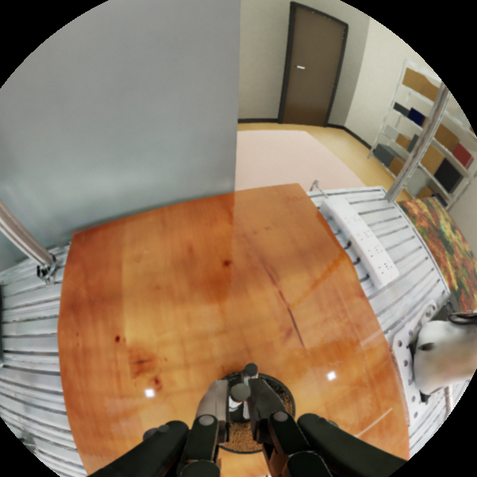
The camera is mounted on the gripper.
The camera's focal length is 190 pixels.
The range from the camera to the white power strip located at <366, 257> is 31 cm.
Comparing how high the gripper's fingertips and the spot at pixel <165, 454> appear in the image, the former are higher.
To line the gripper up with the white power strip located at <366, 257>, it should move 27 cm right and 7 cm up.
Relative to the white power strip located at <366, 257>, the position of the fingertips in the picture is lower.
